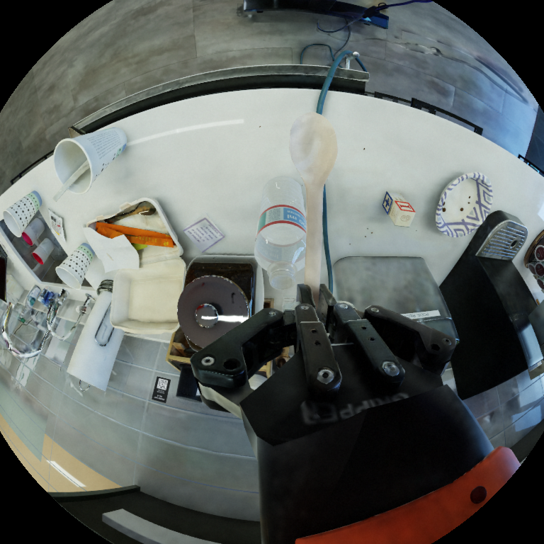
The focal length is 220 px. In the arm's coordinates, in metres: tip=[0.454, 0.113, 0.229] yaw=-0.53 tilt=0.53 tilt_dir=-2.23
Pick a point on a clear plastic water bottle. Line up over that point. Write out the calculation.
Clear plastic water bottle: at (274, 236)
Going straight down, the gripper lands at: (297, 176)
Gap right in the image ≈ -0.030 m
Gap up in the image ≈ 0.000 m
Image right, in the arm's axes = (cos(yaw), sin(yaw)) = (cos(-0.53), sin(-0.53)) = (0.863, -0.506)
Image up, in the arm's axes = (-sin(yaw), cos(yaw)) = (0.506, 0.863)
Move = gap right * image right + gap up * image up = -0.030 * (0.863, -0.506) + 0.000 * (0.506, 0.863) = (-0.026, 0.015) m
Goal = tip + move = (0.454, 0.113) + (-0.026, 0.015) = (0.428, 0.128) m
Distance to move = sqrt((-0.026)^2 + 0.015^2) = 0.030 m
Already lined up (within 0.02 m)? 0.030 >= 0.02, so no
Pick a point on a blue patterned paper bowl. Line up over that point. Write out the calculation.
Blue patterned paper bowl: at (457, 225)
Going straight down, the gripper lands at: (297, 176)
Gap right in the image ≈ 0.346 m
Gap up in the image ≈ -0.038 m
Image right, in the arm's axes = (cos(yaw), sin(yaw)) = (cos(-0.53), sin(-0.53)) = (0.863, -0.506)
Image up, in the arm's axes = (-sin(yaw), cos(yaw)) = (0.506, 0.863)
Move = gap right * image right + gap up * image up = 0.346 * (0.863, -0.506) + (-0.038) * (0.506, 0.863) = (0.279, -0.208) m
Goal = tip + move = (0.454, 0.113) + (0.279, -0.208) = (0.733, -0.095) m
Distance to move = sqrt(0.279^2 + (-0.208)^2) = 0.348 m
Already lined up (within 0.02 m)? 0.348 >= 0.02, so no
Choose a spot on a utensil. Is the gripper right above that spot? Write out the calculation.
Utensil: at (147, 207)
Going straight down, the gripper lands at: (297, 176)
Gap right in the image ≈ -0.276 m
Gap up in the image ≈ -0.048 m
Image right, in the arm's axes = (cos(yaw), sin(yaw)) = (cos(-0.53), sin(-0.53)) = (0.863, -0.506)
Image up, in the arm's axes = (-sin(yaw), cos(yaw)) = (0.506, 0.863)
Move = gap right * image right + gap up * image up = -0.276 * (0.863, -0.506) + (-0.048) * (0.506, 0.863) = (-0.262, 0.098) m
Goal = tip + move = (0.454, 0.113) + (-0.262, 0.098) = (0.192, 0.211) m
Distance to move = sqrt((-0.262)^2 + 0.098^2) = 0.280 m
Lined up (within 0.02 m)? 0.280 >= 0.02, so no
